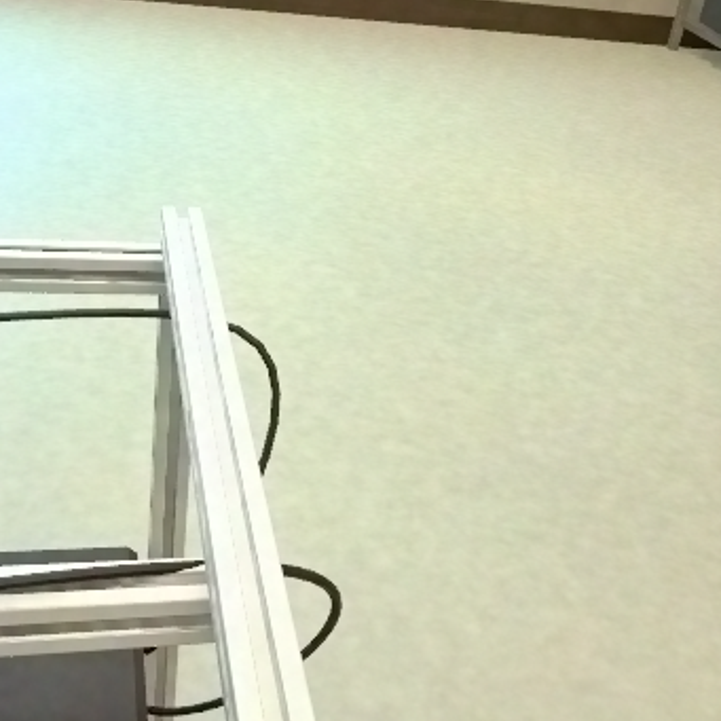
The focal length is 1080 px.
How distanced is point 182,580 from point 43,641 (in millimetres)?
46

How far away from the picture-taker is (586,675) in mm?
1130

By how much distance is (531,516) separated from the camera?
1353 millimetres

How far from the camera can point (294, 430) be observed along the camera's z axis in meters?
1.450

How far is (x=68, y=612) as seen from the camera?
330mm

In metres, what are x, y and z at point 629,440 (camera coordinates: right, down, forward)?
(0.382, 0.115, 1.536)

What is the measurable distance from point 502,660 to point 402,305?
2.595 ft

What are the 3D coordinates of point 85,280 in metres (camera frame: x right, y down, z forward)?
(-0.137, -0.040, 0.540)

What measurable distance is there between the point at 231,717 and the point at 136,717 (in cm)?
20.4

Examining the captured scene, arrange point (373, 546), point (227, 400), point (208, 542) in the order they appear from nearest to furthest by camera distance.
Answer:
1. point (208, 542)
2. point (227, 400)
3. point (373, 546)

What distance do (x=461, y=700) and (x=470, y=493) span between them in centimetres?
34.7

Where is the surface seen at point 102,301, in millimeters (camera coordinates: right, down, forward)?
(-400, -91, 1686)

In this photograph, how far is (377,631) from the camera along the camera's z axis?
1.147 meters

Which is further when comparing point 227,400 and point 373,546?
point 373,546

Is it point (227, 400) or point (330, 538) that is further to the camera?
point (330, 538)

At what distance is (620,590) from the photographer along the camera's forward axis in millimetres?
1253

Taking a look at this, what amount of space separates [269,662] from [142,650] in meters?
0.235

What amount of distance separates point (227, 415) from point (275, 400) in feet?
0.408

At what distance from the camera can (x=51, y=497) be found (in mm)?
1266

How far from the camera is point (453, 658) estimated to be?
112.7cm

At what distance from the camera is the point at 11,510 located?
123.8 cm

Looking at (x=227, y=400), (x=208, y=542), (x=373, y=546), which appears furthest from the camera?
(x=373, y=546)
